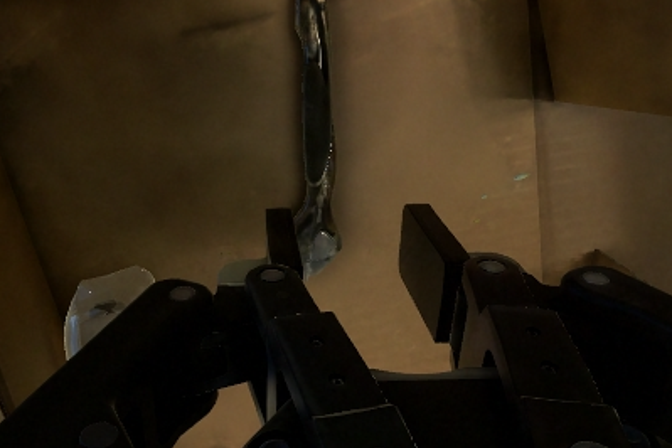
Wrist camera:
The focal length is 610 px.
1. where's the surface at (583, 122) from the tool tip, lateral vertical and depth
right: 12.6 centimetres, then up: 0.5 centimetres, then forward: 10.9 centimetres
2. Which way must you shift to be aligned with the surface at (49, 182): left or right?
left
3. As the gripper's camera sees it, which way, up or down, to aim at the razor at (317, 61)?
up
4. How far in front of the end effector tip, along its axis, is the razor?
roughly 10.4 centimetres
